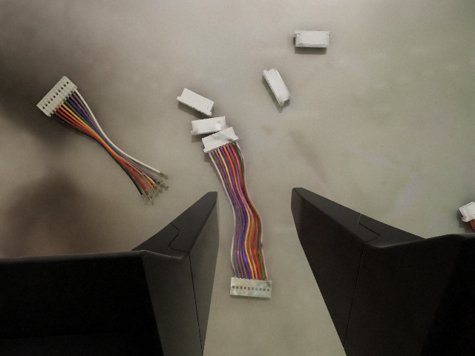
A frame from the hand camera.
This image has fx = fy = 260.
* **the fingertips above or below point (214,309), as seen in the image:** above
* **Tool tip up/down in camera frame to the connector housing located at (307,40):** up
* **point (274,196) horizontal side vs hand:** right
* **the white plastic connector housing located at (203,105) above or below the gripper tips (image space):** above
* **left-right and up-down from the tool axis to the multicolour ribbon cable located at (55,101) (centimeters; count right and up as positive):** (-12.0, 3.2)
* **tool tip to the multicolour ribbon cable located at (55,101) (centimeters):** 14.7
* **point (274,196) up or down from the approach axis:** down
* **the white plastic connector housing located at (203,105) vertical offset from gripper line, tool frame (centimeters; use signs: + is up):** 3.0
